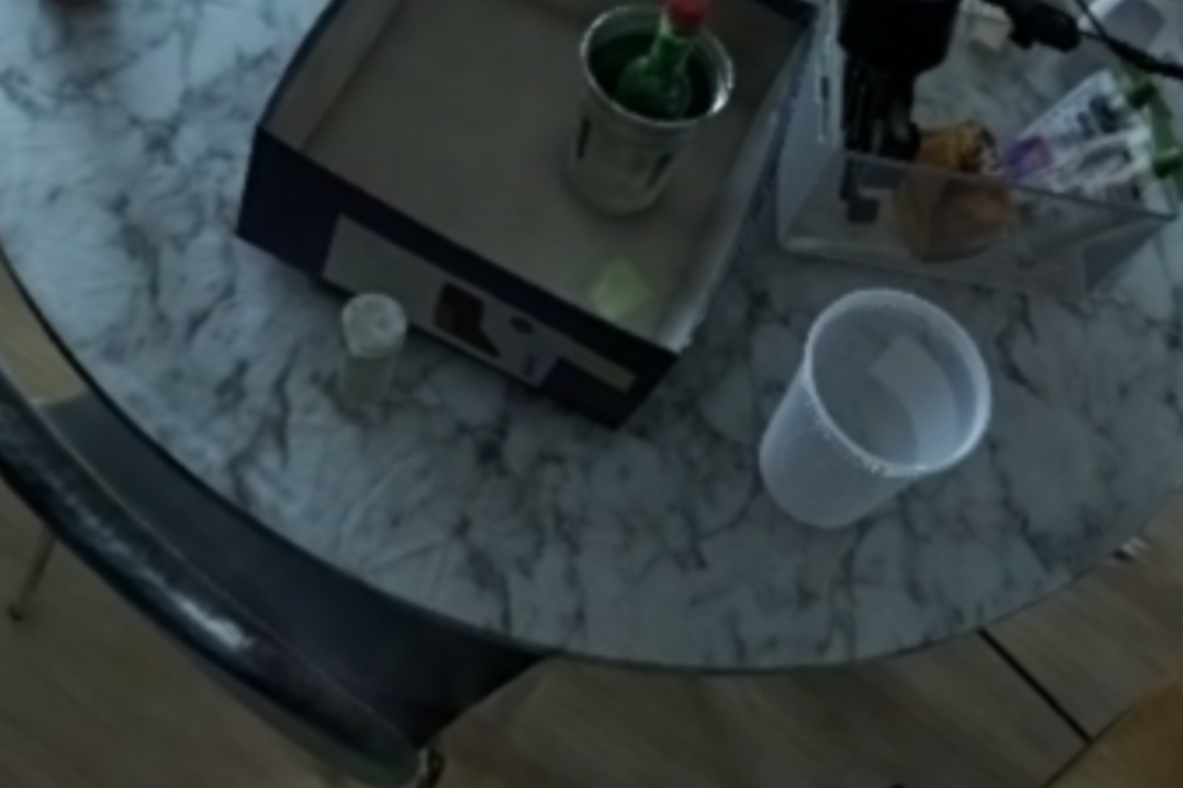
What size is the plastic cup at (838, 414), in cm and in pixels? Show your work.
Physical size ≈ 15.9 cm
Opposite edges: (759, 460), (972, 339)
Size in pixels = sqrt((972 - 759)^2 + (460 - 339)^2) = 245 px
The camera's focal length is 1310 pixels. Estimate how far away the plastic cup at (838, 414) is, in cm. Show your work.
Depth = focal length * physical size / size in pixels = 1310 * 15.9 / 245 = 85.0 cm
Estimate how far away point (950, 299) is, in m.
0.971
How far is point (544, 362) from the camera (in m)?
0.797
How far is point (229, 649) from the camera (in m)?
0.667
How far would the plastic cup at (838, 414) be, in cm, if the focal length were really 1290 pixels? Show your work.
Depth = focal length * physical size / size in pixels = 1290 * 15.9 / 245 = 83.7 cm
